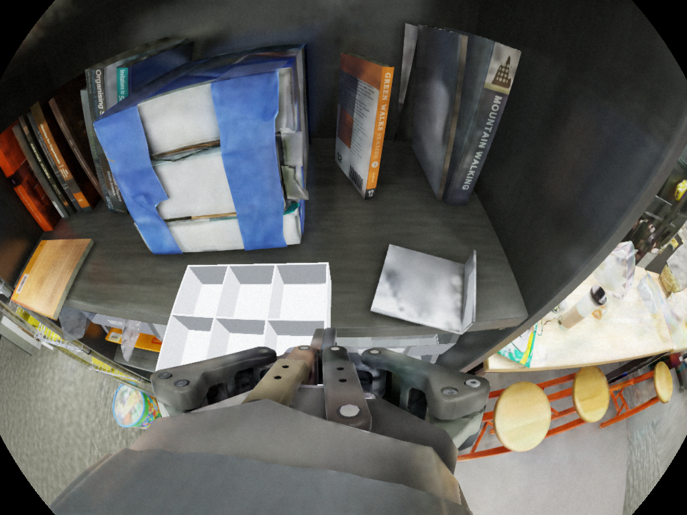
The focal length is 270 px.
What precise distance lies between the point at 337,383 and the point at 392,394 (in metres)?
0.046

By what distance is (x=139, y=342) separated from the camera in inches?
19.79

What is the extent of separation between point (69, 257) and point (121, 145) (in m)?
0.259

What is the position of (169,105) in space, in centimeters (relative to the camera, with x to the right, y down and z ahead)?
(-14.7, -12.8, 16.5)

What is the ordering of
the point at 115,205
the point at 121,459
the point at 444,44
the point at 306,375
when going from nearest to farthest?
the point at 121,459 < the point at 306,375 < the point at 444,44 < the point at 115,205

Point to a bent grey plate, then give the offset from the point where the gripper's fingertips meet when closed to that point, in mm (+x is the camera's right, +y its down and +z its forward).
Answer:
(417, 289), offset (85, -23, 92)

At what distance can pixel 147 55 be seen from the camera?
208 millimetres

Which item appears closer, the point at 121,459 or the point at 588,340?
the point at 121,459

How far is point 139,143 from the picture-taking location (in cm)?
18.0

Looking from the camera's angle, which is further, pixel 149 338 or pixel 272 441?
pixel 149 338

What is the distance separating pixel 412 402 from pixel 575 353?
1.077 metres

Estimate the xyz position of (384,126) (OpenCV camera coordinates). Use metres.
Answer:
(0.046, -0.146, 0.270)

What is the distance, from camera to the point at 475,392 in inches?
2.81

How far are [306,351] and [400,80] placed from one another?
0.422 m

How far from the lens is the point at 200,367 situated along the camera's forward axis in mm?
90

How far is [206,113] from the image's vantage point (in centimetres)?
18.0

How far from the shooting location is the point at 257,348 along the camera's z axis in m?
0.117

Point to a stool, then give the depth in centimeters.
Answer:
[582, 389], 85.1 centimeters

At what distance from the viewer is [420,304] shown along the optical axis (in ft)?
0.807

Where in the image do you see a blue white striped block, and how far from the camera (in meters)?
(181, 162), 0.201 meters
